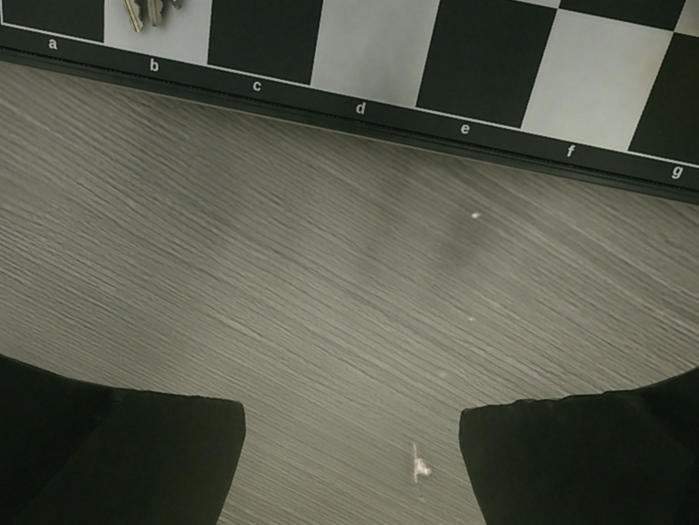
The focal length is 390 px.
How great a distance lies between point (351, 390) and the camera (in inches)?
7.37

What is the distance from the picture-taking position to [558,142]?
0.426 ft

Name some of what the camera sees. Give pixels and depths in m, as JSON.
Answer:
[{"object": "silver keys", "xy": [138, 27], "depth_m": 0.129}]

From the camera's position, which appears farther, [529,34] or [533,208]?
[533,208]

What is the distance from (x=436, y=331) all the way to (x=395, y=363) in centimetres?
2.5

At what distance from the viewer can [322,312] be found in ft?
0.581

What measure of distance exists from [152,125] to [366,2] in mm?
97

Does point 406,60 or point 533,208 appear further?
point 533,208

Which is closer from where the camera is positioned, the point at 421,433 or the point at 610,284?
the point at 610,284

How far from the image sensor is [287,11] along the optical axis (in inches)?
4.93

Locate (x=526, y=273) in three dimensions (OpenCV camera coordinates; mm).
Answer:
(74, 5, 165)

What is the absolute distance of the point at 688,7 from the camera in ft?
0.383

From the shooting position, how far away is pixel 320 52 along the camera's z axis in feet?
0.419

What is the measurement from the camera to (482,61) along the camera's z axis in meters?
0.125

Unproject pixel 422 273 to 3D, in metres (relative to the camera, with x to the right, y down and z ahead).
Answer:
(0.031, 0.005, 0.168)

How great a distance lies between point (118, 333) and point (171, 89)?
0.387ft

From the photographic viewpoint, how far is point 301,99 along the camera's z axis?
13.2 centimetres

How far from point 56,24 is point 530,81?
15.7 centimetres
